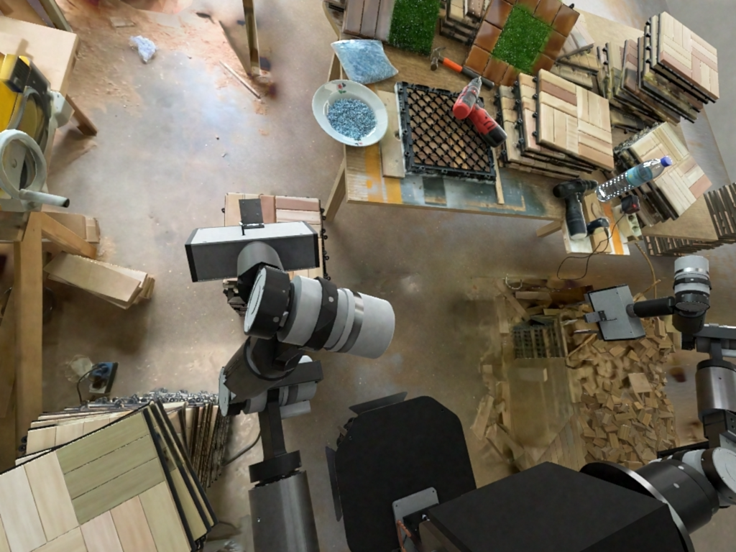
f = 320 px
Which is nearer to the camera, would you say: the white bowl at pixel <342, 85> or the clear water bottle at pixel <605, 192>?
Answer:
white bowl
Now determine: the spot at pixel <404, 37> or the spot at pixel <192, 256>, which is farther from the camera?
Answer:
spot at pixel <404, 37>
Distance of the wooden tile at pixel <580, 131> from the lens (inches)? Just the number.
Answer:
41
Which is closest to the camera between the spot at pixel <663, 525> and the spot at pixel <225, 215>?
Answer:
spot at pixel <663, 525>
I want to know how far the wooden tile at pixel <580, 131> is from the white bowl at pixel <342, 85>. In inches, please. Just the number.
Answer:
30
